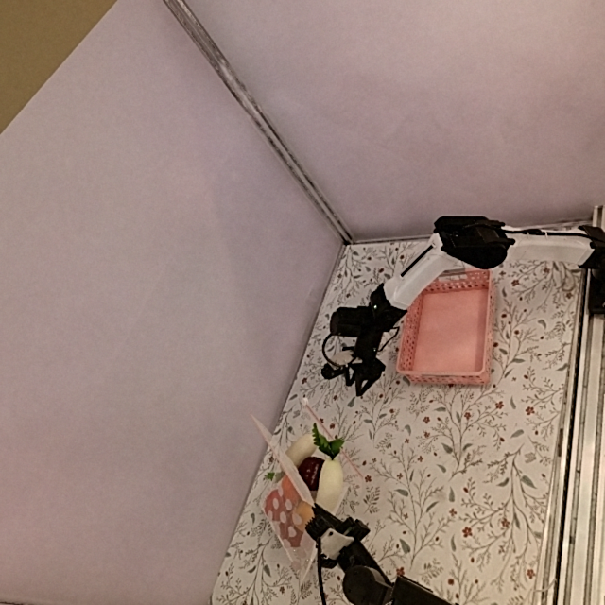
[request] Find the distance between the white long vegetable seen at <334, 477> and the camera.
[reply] 1021mm
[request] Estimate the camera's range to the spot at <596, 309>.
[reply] 1057mm
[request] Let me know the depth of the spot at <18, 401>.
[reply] 843mm
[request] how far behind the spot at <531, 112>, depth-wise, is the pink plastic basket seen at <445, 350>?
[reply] 163mm
